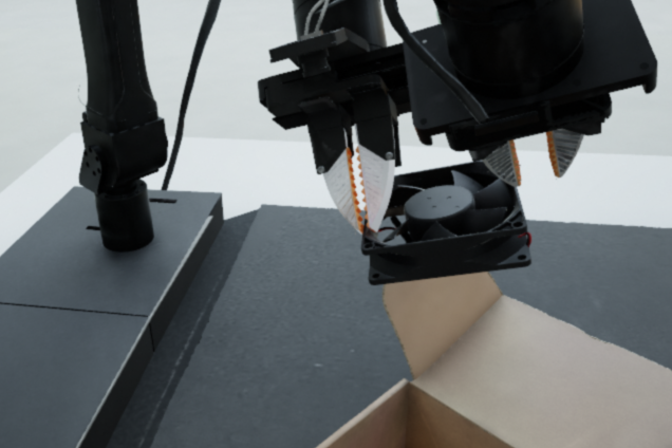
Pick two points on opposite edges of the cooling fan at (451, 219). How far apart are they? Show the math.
Physical size ≈ 9.3 cm
Opposite edges: (363, 230), (522, 211)
Apparent size = √((522 − 363)² + (230 − 211)²) = 160 px
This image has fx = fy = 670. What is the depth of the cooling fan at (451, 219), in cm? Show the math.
Depth = focal length × physical size ÷ apparent size = 670 × 9.3 ÷ 160 = 38.9 cm
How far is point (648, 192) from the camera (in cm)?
96.1
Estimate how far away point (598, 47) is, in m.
0.29
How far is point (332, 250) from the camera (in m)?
0.83
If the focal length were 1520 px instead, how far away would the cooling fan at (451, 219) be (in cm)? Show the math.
Depth = focal length × physical size ÷ apparent size = 1520 × 9.3 ÷ 160 = 88.4 cm
